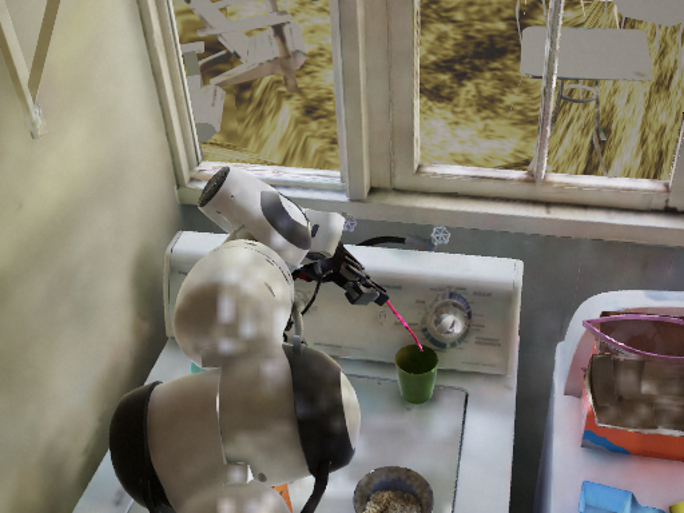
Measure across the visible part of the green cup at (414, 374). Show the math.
Real size ≈ 6.8 cm
Edges: (397, 374), (436, 374)
Size in pixels = 436 − 397 = 39 px
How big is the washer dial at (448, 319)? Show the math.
Real size ≈ 6.0 cm
Edges: (436, 307), (460, 331)
Size in pixels = √((460 − 436)² + (331 − 307)²) = 34 px
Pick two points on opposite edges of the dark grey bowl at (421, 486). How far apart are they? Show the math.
Real size ≈ 11.6 cm
Edges: (355, 489), (431, 489)
Size in pixels = 431 − 355 = 76 px
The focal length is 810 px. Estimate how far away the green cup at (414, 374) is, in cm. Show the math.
Depth = focal length × real size ÷ size in pixels = 810 × 6.8 ÷ 39 = 141.2 cm
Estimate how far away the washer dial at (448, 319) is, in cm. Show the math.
Depth = focal length × real size ÷ size in pixels = 810 × 6.0 ÷ 34 = 142.9 cm
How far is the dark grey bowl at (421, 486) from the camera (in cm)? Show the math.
Depth = focal length × real size ÷ size in pixels = 810 × 11.6 ÷ 76 = 123.6 cm
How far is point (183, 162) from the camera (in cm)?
171.2
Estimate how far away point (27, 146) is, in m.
1.208
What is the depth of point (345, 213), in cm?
165.6
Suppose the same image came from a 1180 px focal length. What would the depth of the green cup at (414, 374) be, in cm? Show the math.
Depth = focal length × real size ÷ size in pixels = 1180 × 6.8 ÷ 39 = 205.7 cm
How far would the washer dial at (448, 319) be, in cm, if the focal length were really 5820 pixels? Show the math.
Depth = focal length × real size ÷ size in pixels = 5820 × 6.0 ÷ 34 = 1027.1 cm
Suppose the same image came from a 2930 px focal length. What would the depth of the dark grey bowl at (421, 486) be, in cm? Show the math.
Depth = focal length × real size ÷ size in pixels = 2930 × 11.6 ÷ 76 = 447.2 cm
